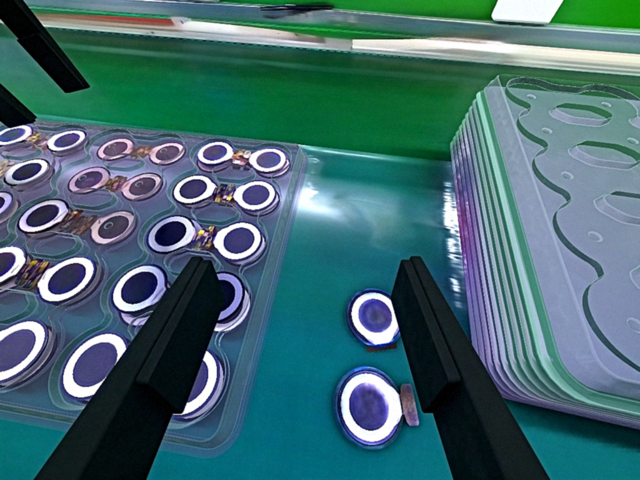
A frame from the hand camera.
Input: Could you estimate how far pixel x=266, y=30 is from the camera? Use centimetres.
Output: The picture puts pixel x=266, y=30 at a depth of 51.1 centimetres.
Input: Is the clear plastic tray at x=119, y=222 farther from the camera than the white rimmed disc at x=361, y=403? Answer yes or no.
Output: yes
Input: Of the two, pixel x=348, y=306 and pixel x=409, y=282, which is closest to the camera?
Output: When pixel x=348, y=306 and pixel x=409, y=282 are compared by distance to the camera, the closer is pixel x=409, y=282.
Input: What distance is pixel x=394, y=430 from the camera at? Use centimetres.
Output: From the look of it, pixel x=394, y=430 is 16.5 centimetres from the camera.
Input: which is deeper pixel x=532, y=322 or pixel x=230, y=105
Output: Of pixel x=532, y=322 and pixel x=230, y=105, the more distant from the viewpoint is pixel x=230, y=105.
